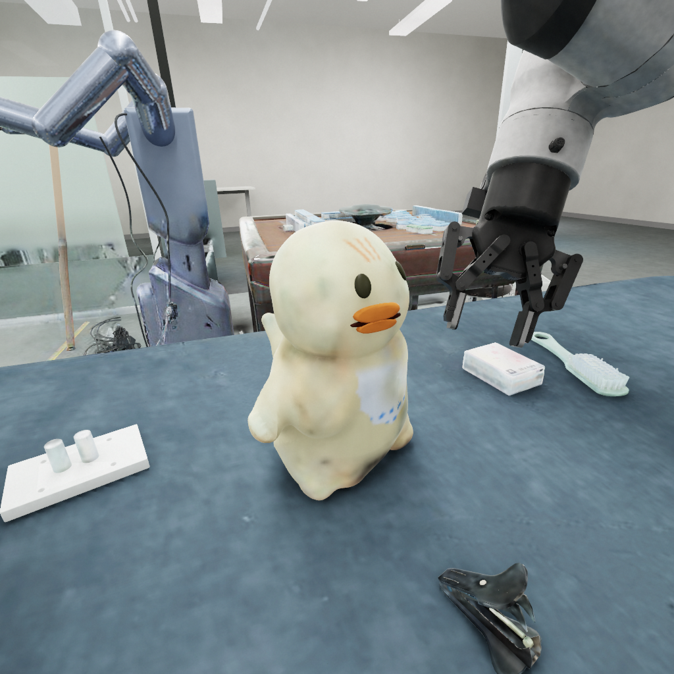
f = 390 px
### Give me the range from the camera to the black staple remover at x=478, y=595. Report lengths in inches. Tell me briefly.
Roughly 7.9 inches from the viewpoint.

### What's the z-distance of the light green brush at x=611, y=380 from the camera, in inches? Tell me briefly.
16.1 inches or so.

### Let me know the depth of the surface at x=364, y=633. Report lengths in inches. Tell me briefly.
The camera is 8.3 inches from the surface at x=364, y=633.

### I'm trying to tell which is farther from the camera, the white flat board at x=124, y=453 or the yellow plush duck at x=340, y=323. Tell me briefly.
Probably the white flat board.

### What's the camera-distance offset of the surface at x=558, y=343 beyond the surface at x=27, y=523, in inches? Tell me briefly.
9.9 inches more distance.

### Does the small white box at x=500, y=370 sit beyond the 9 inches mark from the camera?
yes

